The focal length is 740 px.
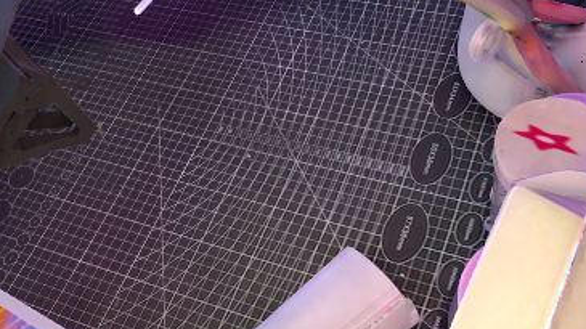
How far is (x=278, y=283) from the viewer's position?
0.61 metres

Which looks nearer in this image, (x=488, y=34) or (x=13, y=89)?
(x=13, y=89)

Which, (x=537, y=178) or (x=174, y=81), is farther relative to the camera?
(x=174, y=81)

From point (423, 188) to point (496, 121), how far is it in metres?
0.09

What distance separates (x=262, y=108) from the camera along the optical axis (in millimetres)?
712

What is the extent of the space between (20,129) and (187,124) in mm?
287

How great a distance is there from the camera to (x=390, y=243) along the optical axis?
608mm

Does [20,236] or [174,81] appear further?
[174,81]

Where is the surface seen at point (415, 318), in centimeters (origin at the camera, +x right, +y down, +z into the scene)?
(8.9, 11.2, 54.3)

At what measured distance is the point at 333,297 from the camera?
1.775ft

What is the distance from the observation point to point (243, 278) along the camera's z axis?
0.62m

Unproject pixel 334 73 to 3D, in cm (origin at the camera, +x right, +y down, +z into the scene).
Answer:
(4.1, -8.9, 71.7)

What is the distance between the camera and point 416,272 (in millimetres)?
590

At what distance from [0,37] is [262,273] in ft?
0.97

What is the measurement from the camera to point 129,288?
63.5cm

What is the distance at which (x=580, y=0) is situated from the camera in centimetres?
56.8

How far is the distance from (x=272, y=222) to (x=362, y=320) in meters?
0.15
